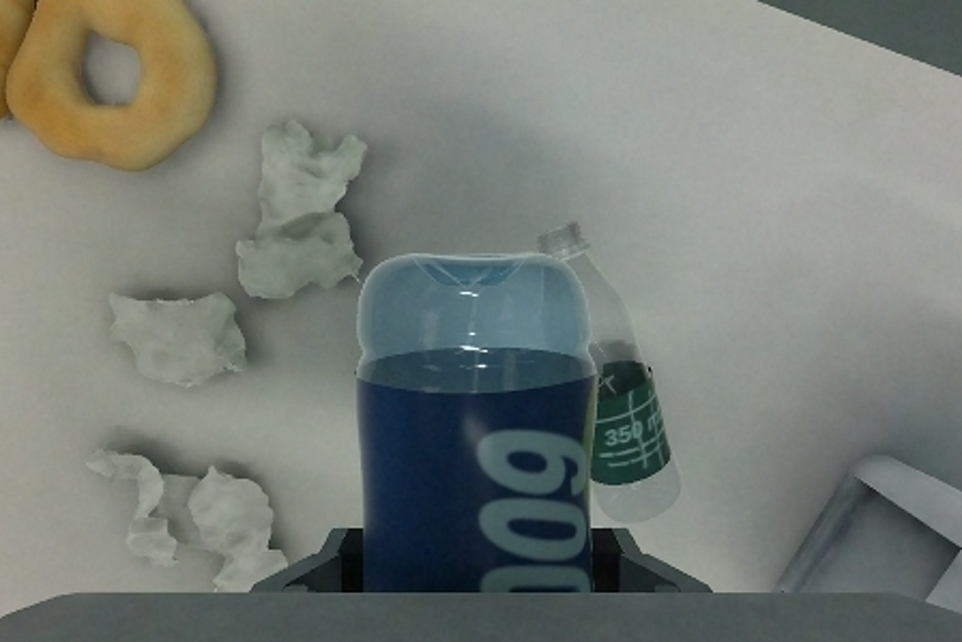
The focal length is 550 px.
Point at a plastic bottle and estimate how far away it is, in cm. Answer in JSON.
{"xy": [441, 398], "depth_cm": 12.7}
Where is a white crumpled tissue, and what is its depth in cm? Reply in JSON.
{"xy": [194, 344], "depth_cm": 31.6}
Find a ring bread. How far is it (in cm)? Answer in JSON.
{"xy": [129, 144], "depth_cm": 29.1}
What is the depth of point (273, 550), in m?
0.345
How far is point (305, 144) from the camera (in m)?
0.309
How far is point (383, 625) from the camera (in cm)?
10.7
